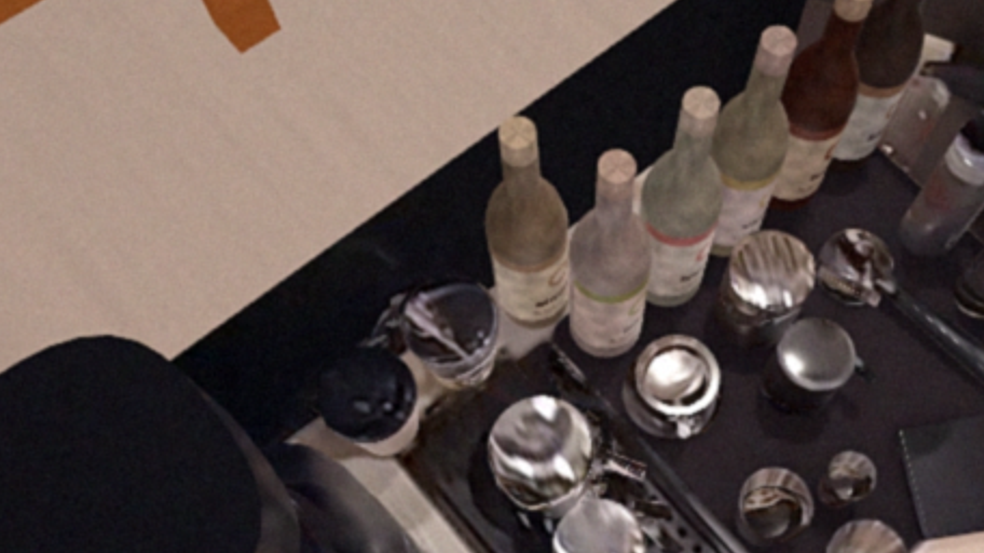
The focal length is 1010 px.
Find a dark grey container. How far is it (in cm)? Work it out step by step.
Pixel: (823, 359)
Edge pixels: (784, 332), (829, 399)
Size in the image = √((829 - 784)² + (399 - 332)²) = 81 px
Real size ≈ 7.1 cm
Depth = focal length × real size / size in the image = 1010 × 7.1 / 81 = 88.5 cm
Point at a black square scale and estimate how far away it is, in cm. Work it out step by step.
Pixel: (950, 467)
Edge pixels: (940, 421), (970, 535)
Size in the image = √((970 - 940)² + (535 - 421)²) = 118 px
Real size ≈ 10.4 cm
Depth = focal length × real size / size in the image = 1010 × 10.4 / 118 = 89.0 cm
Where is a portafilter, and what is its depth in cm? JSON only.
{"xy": [844, 251], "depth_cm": 96.0}
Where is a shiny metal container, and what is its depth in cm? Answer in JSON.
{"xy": [758, 297], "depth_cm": 86.6}
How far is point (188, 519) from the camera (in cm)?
39.6
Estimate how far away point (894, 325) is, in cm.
97.4
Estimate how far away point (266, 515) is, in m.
0.40
